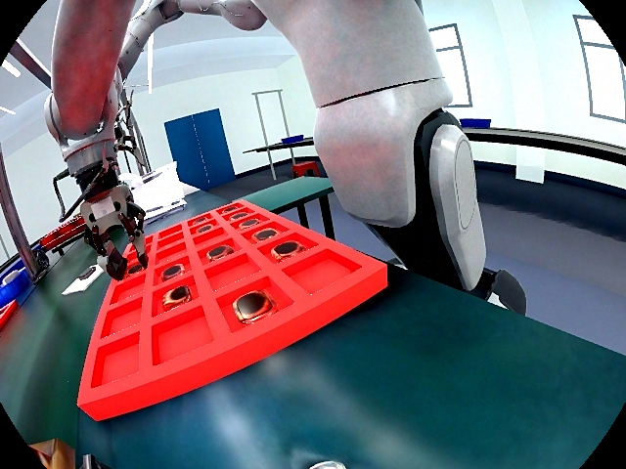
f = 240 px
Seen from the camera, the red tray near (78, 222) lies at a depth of 0.682 meters.
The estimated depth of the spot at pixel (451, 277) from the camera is 0.577 meters.
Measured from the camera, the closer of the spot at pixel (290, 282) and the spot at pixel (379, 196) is the spot at pixel (290, 282).
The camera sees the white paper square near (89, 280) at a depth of 0.341 meters.
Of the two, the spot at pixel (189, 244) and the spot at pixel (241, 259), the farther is the spot at pixel (189, 244).
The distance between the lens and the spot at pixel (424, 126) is 0.282 meters.
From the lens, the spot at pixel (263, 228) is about 0.338 meters away.
